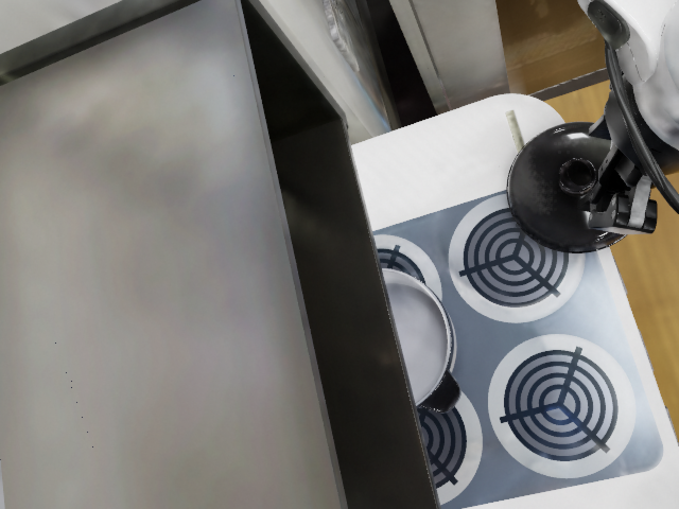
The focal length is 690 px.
Input: Depth estimate for the spot at pixel (587, 164), please. (in metres)
Output: 0.573 metres
Input: Depth estimate for the spot at pixel (412, 355), please. (in metres)
Output: 0.622 metres
Input: Depth estimate for the spot at pixel (428, 372), please. (in metres)
Output: 0.614 metres
Input: Depth estimate for the spot at pixel (415, 381), please. (in metres)
Output: 0.616 metres
